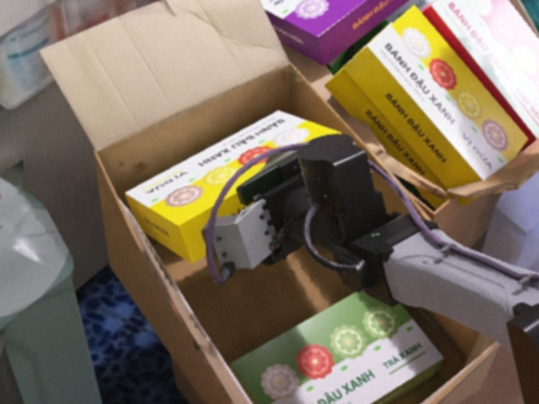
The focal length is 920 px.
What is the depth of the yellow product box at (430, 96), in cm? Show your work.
Actual size ≈ 22.4 cm
Edge pixels: (378, 35), (494, 171)
Size in pixels = √((494 − 378)² + (171 − 35)²) = 179 px
Distance = focal length × actual size ÷ size in pixels = 920 × 22.4 ÷ 179 = 115.1 cm
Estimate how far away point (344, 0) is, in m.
1.26
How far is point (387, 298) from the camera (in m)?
0.85
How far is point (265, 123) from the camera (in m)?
1.17
